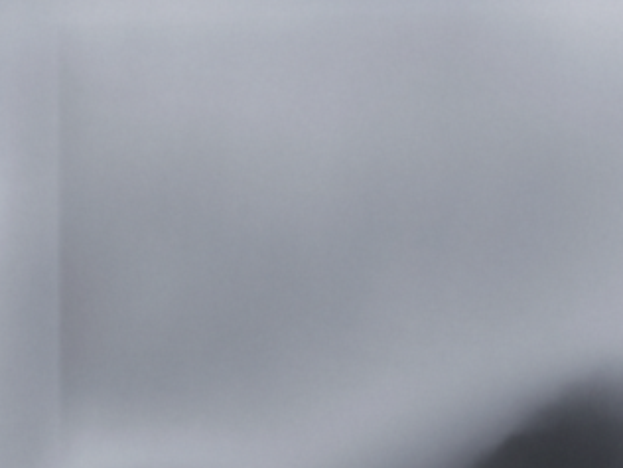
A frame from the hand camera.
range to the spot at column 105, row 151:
112 mm
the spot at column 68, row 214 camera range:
112 mm
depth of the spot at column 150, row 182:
112 mm
